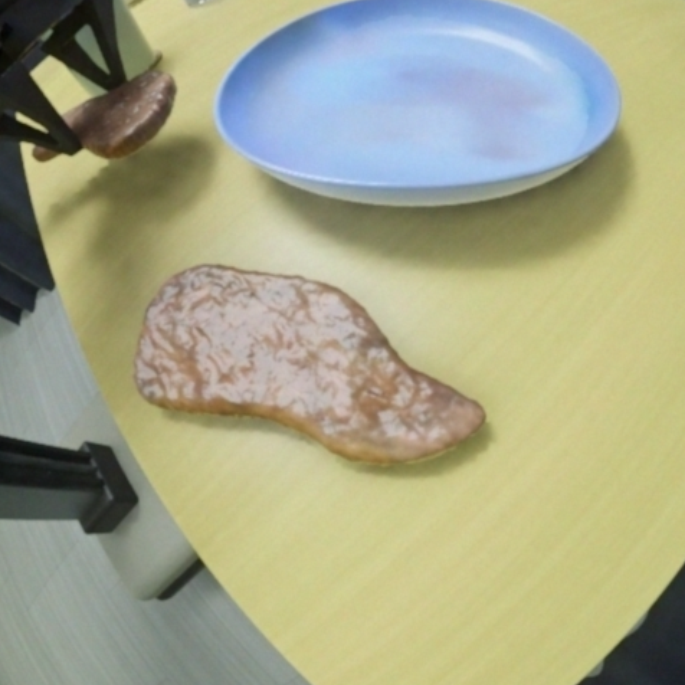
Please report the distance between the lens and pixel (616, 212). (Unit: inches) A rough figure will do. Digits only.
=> 6
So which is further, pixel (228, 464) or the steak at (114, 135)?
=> steak at (114, 135)
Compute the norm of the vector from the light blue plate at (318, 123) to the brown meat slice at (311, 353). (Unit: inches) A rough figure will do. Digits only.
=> 5
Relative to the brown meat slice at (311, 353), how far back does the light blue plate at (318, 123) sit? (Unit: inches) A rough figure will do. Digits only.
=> 2
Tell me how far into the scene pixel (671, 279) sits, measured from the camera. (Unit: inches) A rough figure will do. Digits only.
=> 5
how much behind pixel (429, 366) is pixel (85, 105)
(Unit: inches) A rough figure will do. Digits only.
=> 2
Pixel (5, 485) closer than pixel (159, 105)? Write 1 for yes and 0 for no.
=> 0
